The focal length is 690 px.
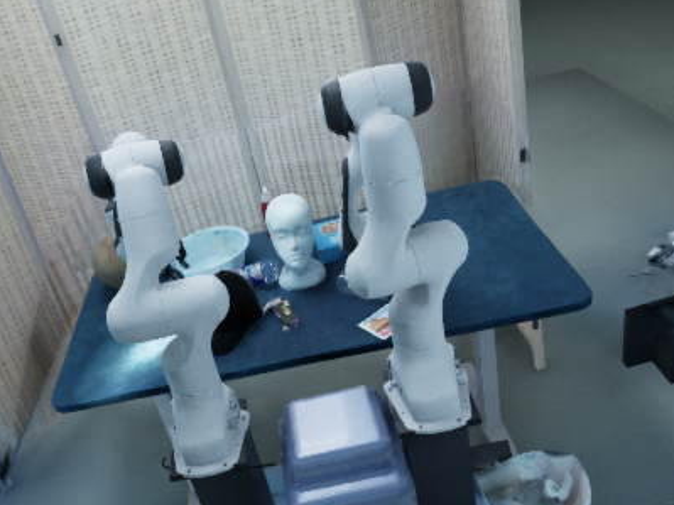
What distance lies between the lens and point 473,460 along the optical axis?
198.3 centimetres

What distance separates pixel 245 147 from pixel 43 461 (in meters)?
1.480

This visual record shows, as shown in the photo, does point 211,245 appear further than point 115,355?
Yes

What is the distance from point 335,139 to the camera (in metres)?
2.348

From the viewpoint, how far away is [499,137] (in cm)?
243.4

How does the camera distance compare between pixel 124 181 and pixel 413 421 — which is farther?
pixel 413 421

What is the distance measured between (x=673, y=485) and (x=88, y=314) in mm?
1830

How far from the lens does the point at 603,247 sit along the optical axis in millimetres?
3252

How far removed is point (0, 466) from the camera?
2500 millimetres

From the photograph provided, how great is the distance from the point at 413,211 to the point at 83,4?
132.1 centimetres

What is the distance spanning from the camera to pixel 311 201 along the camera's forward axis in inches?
98.83

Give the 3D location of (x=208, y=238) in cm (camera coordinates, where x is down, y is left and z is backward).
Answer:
(-4.4, 42.2, -224.2)

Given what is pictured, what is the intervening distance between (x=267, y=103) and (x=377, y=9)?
0.476 metres

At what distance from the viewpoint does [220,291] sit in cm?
138.2

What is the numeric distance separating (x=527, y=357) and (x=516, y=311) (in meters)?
1.027

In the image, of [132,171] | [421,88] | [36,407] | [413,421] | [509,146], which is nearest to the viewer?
[421,88]

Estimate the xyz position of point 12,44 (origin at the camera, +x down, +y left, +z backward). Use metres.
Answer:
(-0.645, 1.003, -2.056)

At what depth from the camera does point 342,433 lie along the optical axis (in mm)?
1463

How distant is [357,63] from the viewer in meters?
2.186

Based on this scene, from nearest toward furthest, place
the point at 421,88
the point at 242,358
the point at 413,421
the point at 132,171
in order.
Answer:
1. the point at 421,88
2. the point at 132,171
3. the point at 413,421
4. the point at 242,358

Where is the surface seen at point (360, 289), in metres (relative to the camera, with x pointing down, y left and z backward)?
(0.073, -0.045, -1.360)

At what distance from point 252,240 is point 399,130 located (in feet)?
3.773

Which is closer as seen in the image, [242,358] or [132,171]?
[132,171]
